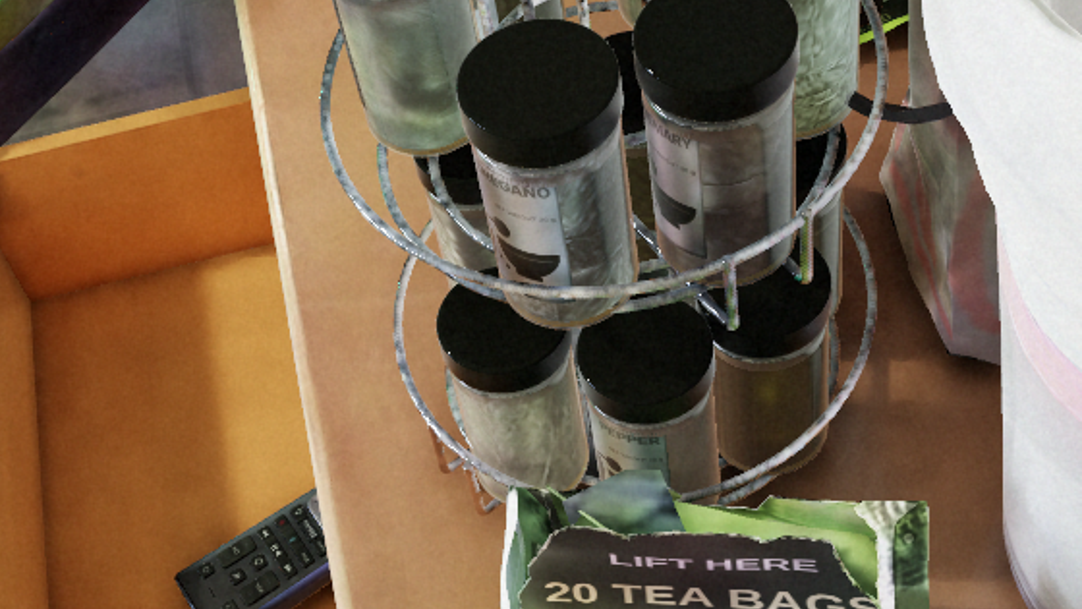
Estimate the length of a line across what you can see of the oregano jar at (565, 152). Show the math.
Actual size ≈ 4.2 cm
Opposite edges: (475, 161), (623, 147)
Size in the image = √((623 - 475)² + (161 - 147)²) = 149 px
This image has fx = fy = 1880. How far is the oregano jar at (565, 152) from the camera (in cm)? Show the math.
Depth = focal length · actual size / size in the image = 1880 · 4.2 / 149 = 53.0 cm
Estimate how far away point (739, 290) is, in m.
0.621
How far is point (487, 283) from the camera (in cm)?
55.2
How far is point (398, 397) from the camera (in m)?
0.744
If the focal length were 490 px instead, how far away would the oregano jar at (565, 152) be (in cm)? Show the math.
Depth = focal length · actual size / size in the image = 490 · 4.2 / 149 = 13.8 cm
